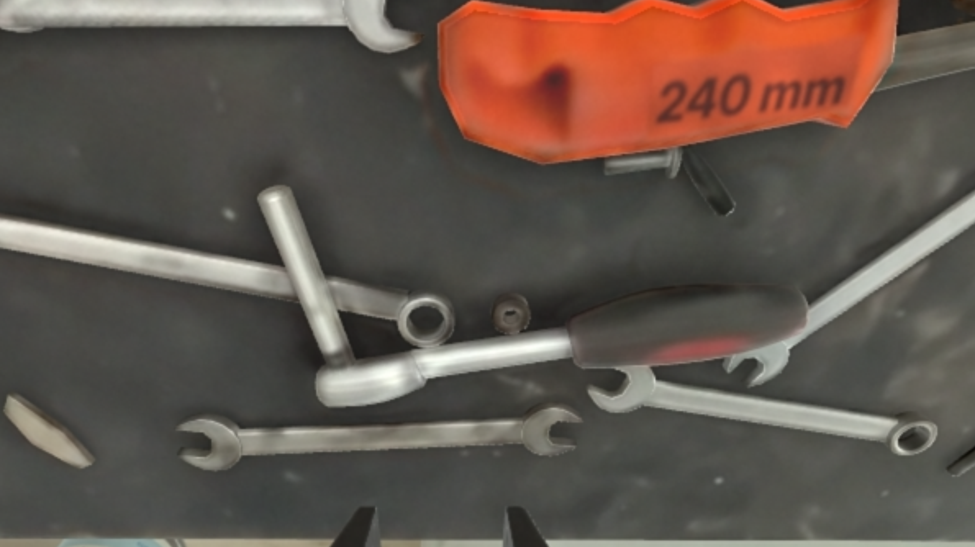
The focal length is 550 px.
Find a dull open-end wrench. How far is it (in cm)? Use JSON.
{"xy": [458, 434], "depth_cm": 18.8}
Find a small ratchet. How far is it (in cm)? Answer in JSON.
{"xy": [607, 330], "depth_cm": 15.3}
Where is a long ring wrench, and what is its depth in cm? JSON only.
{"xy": [208, 264], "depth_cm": 15.6}
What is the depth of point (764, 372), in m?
0.18
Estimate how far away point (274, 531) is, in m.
0.21
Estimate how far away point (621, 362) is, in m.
0.16
